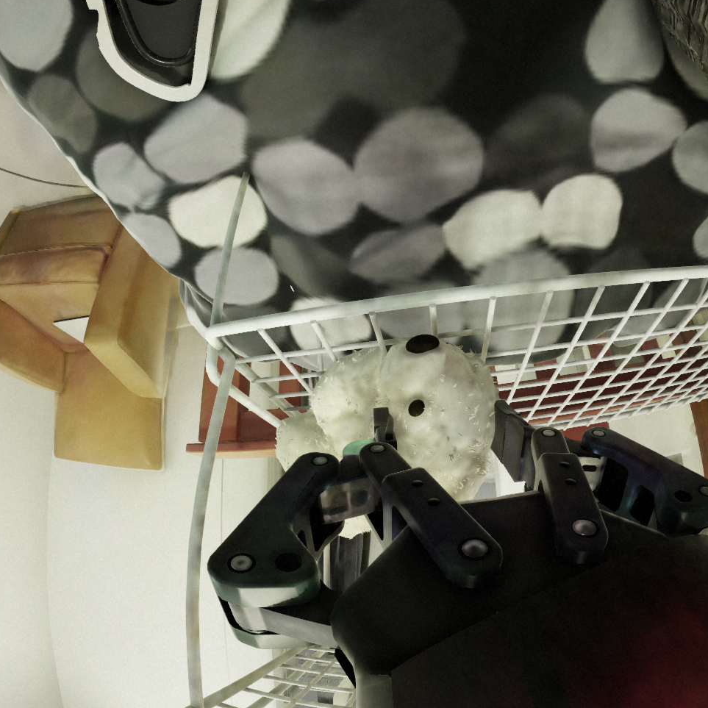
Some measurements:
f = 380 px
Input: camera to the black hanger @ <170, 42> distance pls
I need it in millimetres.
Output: 147 mm
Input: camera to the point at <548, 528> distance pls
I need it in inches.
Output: 3.0 in
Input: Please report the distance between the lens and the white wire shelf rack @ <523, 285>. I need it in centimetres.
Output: 15.1 cm
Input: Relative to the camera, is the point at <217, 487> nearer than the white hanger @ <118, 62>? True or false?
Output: false
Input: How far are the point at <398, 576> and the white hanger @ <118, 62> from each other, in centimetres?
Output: 27.2 cm
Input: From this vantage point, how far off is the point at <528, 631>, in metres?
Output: 0.031 m
